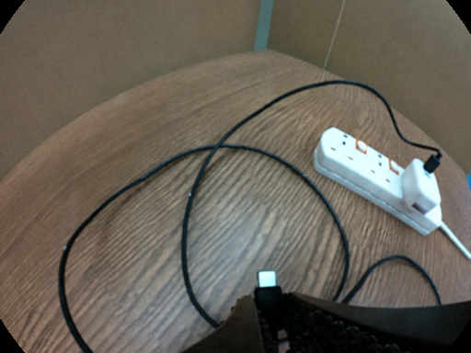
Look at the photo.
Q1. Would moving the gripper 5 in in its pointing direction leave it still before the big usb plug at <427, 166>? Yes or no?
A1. no

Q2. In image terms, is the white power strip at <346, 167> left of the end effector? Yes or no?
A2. no

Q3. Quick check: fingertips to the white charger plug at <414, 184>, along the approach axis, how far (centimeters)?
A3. roughly 7.0 cm

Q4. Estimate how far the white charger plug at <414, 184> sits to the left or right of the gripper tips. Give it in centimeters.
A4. 16.9 cm right

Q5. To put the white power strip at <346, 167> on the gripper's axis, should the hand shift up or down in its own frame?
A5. up

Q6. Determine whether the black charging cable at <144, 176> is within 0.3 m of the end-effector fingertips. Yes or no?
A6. yes

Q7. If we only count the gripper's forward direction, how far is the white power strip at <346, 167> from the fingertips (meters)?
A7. roughly 0.112 m

